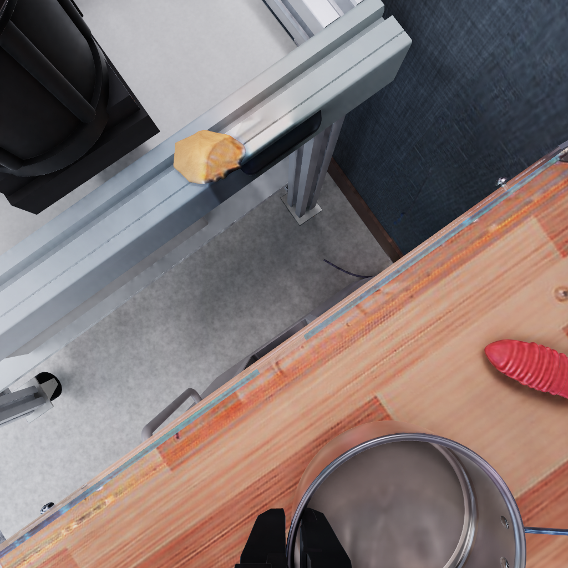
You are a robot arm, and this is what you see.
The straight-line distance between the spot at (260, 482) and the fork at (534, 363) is 15.8 cm.
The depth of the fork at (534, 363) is 18.4 cm.
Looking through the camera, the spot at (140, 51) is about 26.2 cm away.
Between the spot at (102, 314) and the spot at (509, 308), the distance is 55.0 cm.
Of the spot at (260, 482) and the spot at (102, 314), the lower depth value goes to the spot at (260, 482).
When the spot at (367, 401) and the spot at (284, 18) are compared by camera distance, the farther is the spot at (284, 18).
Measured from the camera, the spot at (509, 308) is 20.0 cm away.
